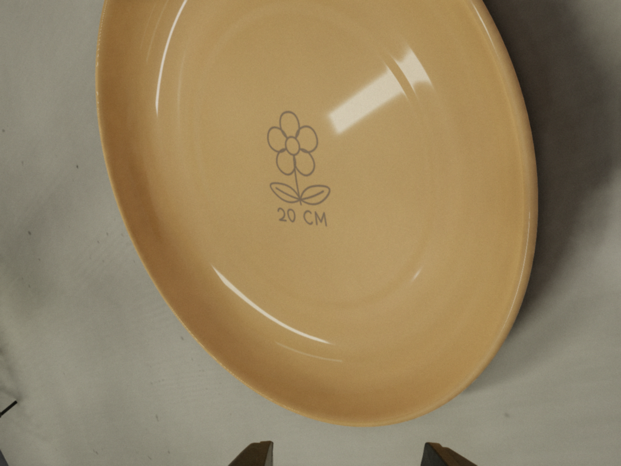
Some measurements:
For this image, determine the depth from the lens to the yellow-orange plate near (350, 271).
21.0 centimetres or so.
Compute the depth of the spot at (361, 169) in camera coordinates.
Estimated at 19.0 centimetres.
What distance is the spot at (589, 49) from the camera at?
13.7 centimetres, roughly.
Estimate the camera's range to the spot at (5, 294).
Somewhere near 51.6 centimetres.
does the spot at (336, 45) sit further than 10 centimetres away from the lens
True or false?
True
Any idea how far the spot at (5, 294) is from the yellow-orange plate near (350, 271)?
About 44.2 centimetres.
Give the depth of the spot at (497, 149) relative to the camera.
15.1 centimetres, roughly.
